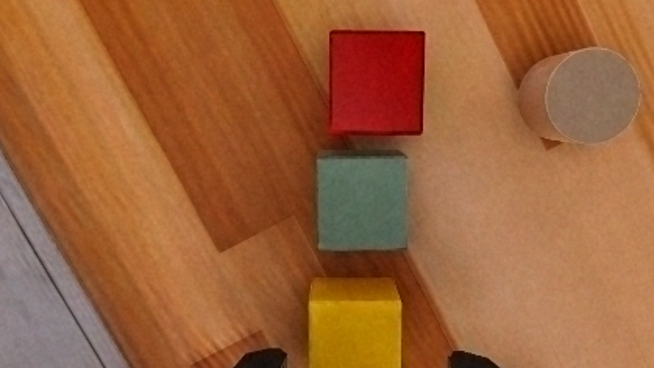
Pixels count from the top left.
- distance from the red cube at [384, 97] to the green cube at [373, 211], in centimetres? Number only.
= 3.5
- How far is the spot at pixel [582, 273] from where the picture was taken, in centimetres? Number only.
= 22.4
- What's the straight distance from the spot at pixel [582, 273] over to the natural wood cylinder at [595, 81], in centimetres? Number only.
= 7.5
